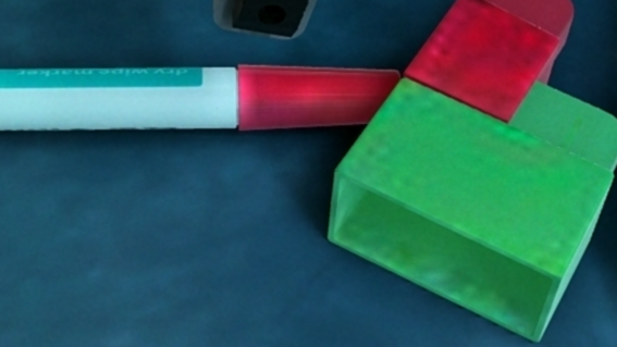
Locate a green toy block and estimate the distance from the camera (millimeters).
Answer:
(498, 207), 312 millimeters

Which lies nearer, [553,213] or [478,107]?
[553,213]

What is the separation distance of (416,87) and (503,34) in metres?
0.03

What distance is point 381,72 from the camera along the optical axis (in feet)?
1.18

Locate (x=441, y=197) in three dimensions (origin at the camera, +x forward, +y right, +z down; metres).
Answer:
(0.313, 0.033, 0.006)

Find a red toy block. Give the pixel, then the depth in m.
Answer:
(459, 64), 0.341 m

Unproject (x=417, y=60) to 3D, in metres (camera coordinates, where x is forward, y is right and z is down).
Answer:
(0.341, 0.029, -0.031)

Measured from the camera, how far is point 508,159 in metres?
0.32

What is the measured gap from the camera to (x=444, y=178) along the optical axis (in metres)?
0.32

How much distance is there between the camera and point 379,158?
1.050 ft

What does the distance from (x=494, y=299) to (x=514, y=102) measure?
0.05 m

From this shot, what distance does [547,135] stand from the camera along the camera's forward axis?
33.1 centimetres

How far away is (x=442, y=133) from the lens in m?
0.33

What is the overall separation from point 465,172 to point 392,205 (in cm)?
3.5

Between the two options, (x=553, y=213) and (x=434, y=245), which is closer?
(x=553, y=213)

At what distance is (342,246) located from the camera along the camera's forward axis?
0.34 m

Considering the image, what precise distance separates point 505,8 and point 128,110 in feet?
0.36

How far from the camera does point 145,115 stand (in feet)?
1.15
